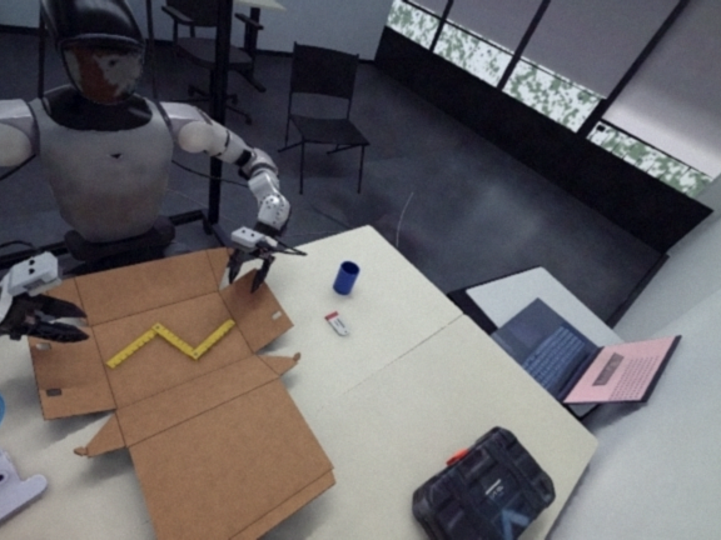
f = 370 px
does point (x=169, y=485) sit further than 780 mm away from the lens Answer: no
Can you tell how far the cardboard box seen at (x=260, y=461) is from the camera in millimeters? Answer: 553 mm
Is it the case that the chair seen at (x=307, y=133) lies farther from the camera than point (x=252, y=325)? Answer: yes
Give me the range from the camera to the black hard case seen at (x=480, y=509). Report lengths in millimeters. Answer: 607 mm
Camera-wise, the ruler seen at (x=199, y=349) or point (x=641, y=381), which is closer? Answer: the ruler seen at (x=199, y=349)
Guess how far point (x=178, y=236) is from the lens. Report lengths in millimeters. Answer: 1939 mm
